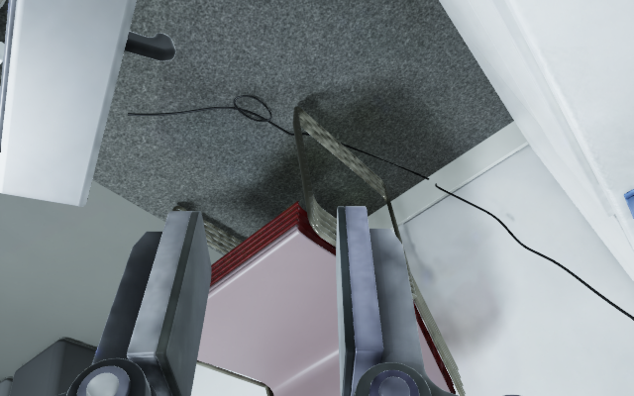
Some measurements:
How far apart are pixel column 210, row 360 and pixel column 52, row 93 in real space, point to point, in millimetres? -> 1335 millimetres or so.
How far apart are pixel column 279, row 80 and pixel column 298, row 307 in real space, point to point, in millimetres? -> 623 millimetres or so.
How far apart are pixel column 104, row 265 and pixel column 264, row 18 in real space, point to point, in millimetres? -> 1057 millimetres or so.
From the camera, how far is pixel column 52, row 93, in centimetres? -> 12.5 centimetres, roughly.
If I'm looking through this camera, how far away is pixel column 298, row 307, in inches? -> The camera is 50.2 inches from pixel column 298, row 307.
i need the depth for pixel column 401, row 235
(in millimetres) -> Its depth is about 1821 millimetres.
